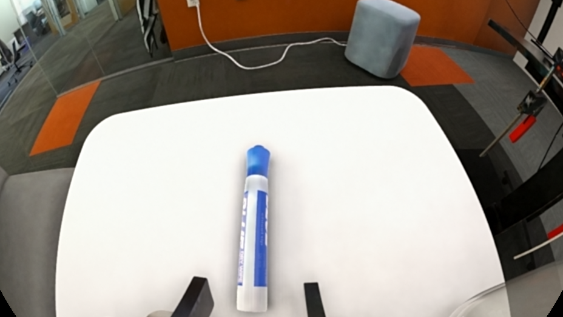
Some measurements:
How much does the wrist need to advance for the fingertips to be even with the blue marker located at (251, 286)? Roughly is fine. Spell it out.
One centimetre

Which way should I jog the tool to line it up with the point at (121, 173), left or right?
Left

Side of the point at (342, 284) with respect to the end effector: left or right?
Right

